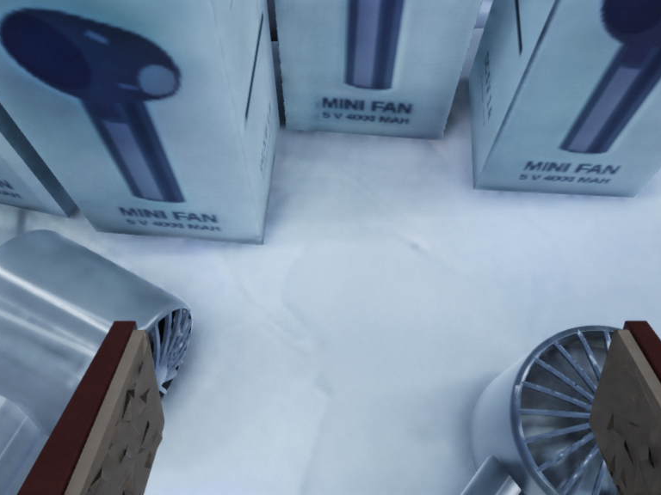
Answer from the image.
gripper nearer the point at [528, 423] vs the point at [386, 19]:
the point at [528, 423]
L/R offset from the fingertips to the point at [653, 82]:
right by 95 millimeters
